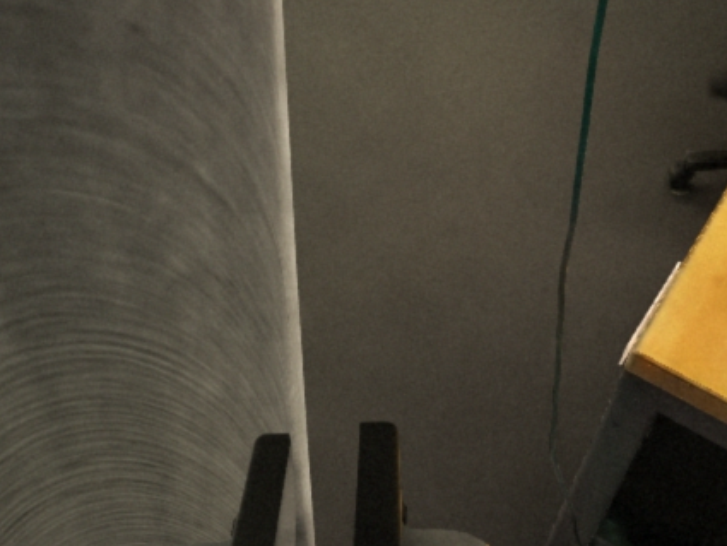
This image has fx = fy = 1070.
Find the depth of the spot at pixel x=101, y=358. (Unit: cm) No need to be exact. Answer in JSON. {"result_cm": 23}
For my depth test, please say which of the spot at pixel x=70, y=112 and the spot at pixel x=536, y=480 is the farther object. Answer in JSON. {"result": "spot at pixel x=536, y=480"}
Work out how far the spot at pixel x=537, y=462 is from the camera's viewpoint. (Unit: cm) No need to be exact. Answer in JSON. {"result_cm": 203}
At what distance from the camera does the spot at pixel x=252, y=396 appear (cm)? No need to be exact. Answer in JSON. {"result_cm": 20}
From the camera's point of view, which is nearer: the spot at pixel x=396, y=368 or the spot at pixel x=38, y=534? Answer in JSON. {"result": "spot at pixel x=38, y=534"}
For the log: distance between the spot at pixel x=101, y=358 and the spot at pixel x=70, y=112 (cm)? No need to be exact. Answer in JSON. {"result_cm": 7}
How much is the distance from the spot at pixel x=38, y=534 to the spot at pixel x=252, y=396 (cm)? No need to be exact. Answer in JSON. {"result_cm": 11}
